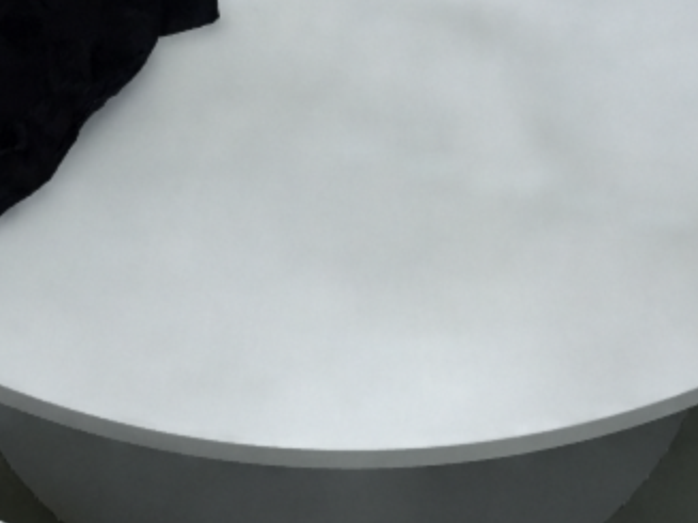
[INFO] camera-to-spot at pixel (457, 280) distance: 150cm
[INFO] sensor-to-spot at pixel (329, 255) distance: 150cm
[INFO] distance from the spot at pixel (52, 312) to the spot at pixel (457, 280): 20cm
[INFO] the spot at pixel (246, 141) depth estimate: 153cm
